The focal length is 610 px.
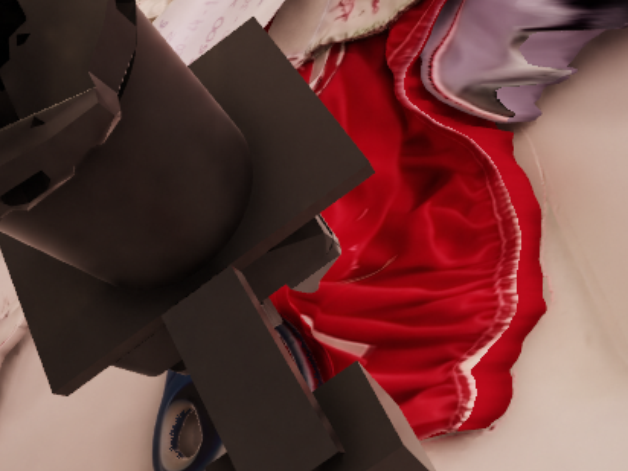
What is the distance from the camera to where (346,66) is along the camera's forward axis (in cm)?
32.5

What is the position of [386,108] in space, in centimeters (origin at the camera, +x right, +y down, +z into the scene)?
(3.7, -6.5, 31.6)

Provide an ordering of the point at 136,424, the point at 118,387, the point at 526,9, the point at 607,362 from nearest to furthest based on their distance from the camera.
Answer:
1. the point at 607,362
2. the point at 526,9
3. the point at 136,424
4. the point at 118,387

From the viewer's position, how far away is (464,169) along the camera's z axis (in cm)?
29.1

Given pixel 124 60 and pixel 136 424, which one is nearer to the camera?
pixel 124 60

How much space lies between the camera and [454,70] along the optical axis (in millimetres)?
288

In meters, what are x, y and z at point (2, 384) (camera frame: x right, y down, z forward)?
(-0.194, 0.093, 0.378)

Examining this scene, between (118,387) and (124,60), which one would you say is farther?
(118,387)

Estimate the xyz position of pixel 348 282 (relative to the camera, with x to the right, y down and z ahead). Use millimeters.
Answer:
(16, 22, 280)

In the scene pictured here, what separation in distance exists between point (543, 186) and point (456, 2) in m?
0.093

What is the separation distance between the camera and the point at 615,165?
0.271 meters

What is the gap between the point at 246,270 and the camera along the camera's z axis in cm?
17.1

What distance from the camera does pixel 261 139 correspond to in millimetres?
167

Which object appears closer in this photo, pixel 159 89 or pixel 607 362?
pixel 159 89

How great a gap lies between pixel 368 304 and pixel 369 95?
11.8cm

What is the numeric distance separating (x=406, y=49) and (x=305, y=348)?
144 mm

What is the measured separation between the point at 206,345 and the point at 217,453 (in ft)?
0.498

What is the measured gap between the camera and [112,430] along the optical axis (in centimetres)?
31.6

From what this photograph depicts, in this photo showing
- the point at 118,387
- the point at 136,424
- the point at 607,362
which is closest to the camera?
the point at 607,362

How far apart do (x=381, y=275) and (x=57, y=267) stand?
0.146 meters

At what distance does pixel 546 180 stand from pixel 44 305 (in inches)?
8.63

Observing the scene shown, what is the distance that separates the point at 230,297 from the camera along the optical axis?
135 millimetres

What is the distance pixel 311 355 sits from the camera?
10.87 inches
